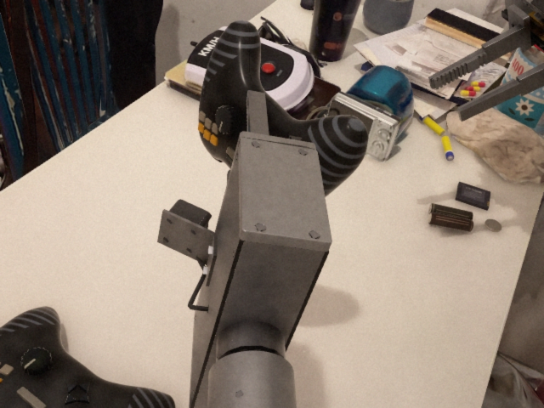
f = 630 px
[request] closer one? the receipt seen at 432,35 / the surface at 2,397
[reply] The surface at 2,397
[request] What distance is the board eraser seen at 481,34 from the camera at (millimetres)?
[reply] 936 mm
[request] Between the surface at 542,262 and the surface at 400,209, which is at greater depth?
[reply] The surface at 542,262
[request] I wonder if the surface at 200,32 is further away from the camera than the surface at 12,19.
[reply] Yes
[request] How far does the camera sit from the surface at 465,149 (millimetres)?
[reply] 844 mm
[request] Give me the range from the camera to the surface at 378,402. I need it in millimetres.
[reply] 533 mm
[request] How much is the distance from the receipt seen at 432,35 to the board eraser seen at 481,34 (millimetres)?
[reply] 72 mm
